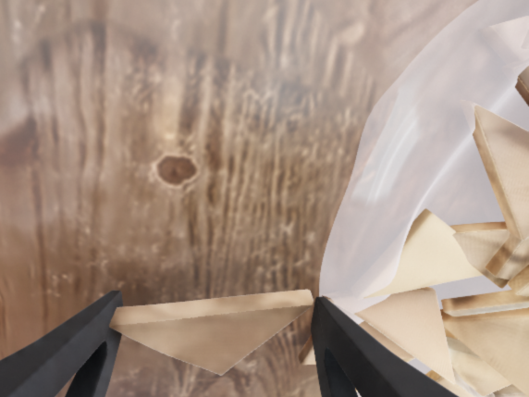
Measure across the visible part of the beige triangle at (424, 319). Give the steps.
Real span ≈ 2.6 cm
Endpoints: (404, 349), (438, 301)
Span in the image = √((438 − 404)² + (349 − 301)²) = 59 px
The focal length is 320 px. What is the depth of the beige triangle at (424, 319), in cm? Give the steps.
Depth = focal length × real span / span in the image = 320 × 2.6 / 59 = 14.1 cm
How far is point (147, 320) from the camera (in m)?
0.094
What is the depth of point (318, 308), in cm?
9.9
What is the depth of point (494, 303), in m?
0.132
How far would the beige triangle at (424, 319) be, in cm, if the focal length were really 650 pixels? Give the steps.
Depth = focal length × real span / span in the image = 650 × 2.6 / 59 = 28.6 cm
